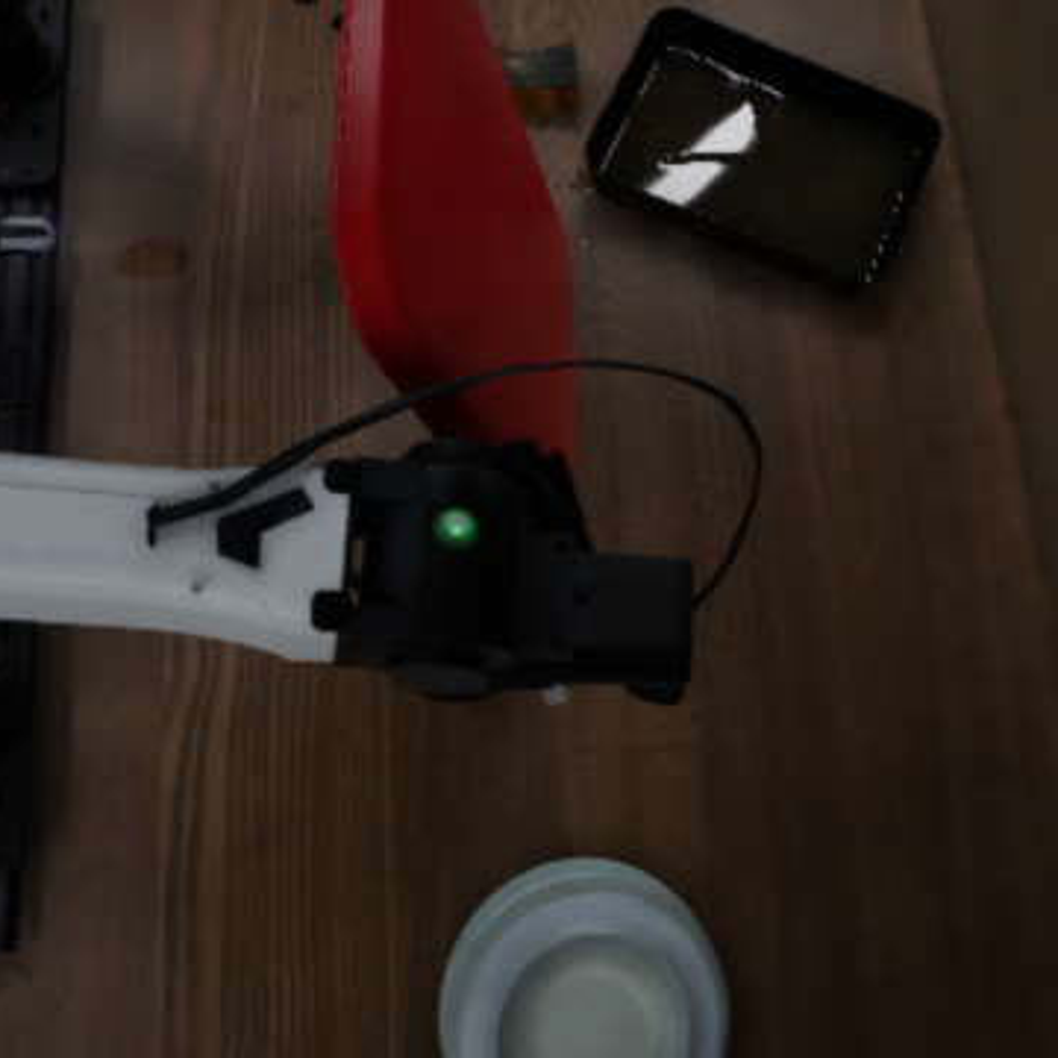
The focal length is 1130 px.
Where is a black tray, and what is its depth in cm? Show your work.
Position in the image: (818, 163)
Edges: (614, 90), (910, 215)
Apparent span = sqrt((910 - 614)**2 + (215 - 90)**2) = 321 px
Real span ~ 27.1 cm
Depth = focal length * real span / apparent span = 1130 * 27.1 / 321 = 95.4 cm
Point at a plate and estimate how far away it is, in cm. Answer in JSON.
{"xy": [533, 877], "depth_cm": 74.5}
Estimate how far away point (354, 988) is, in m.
0.73
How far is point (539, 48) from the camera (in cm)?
98.4
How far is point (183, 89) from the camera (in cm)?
92.7
